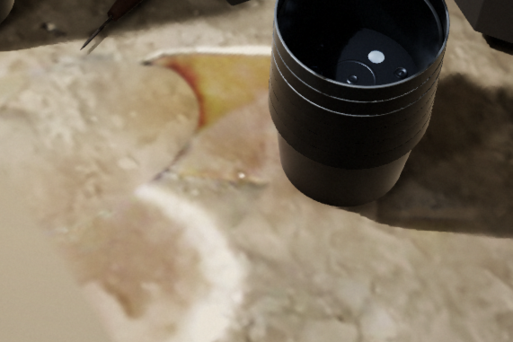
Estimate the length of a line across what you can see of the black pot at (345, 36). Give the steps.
Real size ≈ 14.4 cm
Edges: (274, 11), (447, 40)
Apparent size = sqrt((447 - 274)^2 + (40 - 11)^2) = 175 px
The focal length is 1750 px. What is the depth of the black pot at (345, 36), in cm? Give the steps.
Distance from the camera = focal length * real size / apparent size = 1750 * 14.4 / 175 = 144.0 cm
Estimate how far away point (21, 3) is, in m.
1.659
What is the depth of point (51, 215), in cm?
151.5
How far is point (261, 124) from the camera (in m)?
1.595
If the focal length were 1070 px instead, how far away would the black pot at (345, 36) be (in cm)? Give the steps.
Distance from the camera = focal length * real size / apparent size = 1070 * 14.4 / 175 = 88.0 cm
